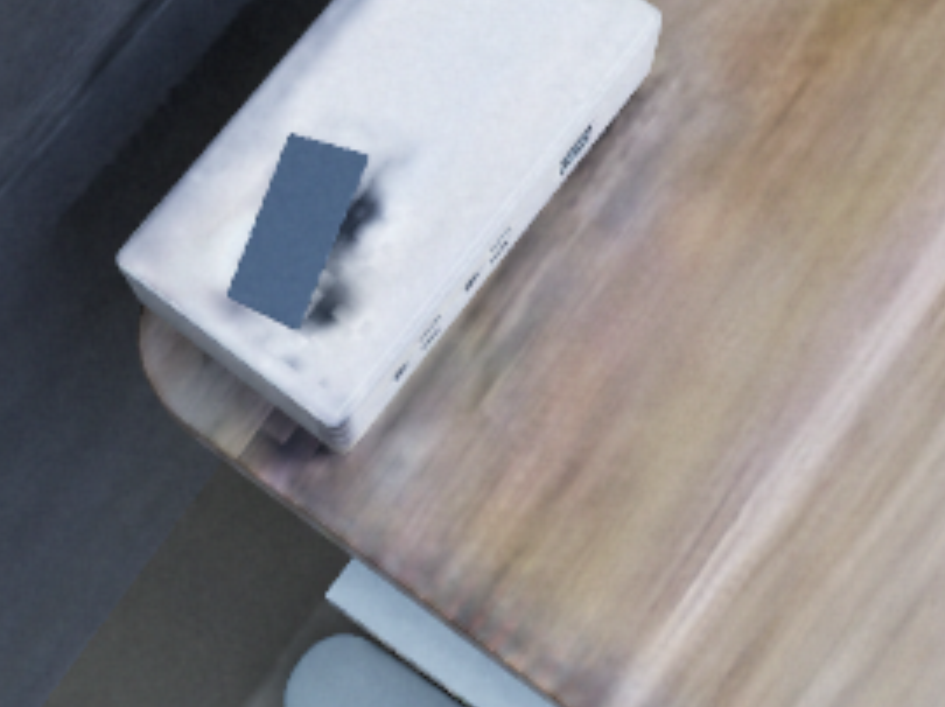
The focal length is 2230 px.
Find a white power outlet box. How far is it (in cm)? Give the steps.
Position in the image: (428, 187)
Edges: (280, 62), (511, 244)
Size in the image = √((511 - 280)² + (244 - 62)²) = 294 px
True size ≈ 7.7 cm
Distance = focal length × true size / size in the image = 2230 × 7.7 / 294 = 58.4 cm
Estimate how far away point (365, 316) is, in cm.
55.4
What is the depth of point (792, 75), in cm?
63.2
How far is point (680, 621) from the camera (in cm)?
58.5
